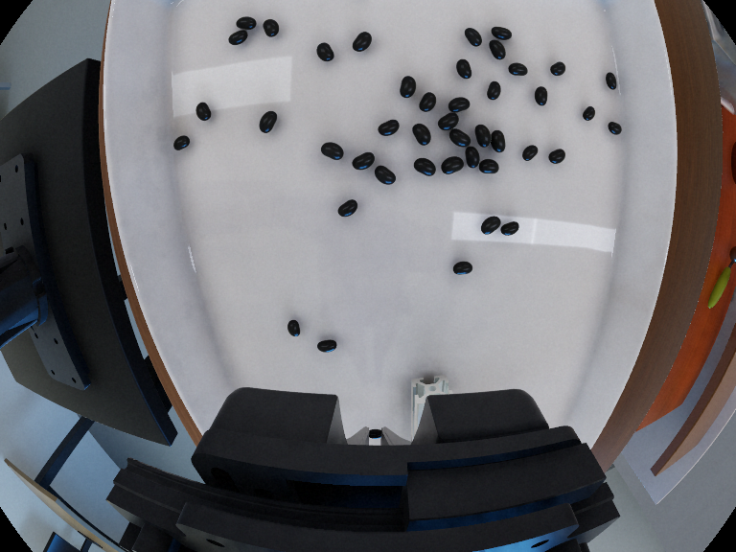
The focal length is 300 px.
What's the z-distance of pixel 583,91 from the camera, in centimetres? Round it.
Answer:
10 cm.
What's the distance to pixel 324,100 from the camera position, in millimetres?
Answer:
108 mm.
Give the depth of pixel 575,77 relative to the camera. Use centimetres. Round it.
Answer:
10 cm.
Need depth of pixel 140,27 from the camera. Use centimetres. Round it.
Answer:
7 cm.
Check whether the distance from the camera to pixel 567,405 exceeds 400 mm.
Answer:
No.
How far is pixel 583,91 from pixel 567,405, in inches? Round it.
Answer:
8 in.
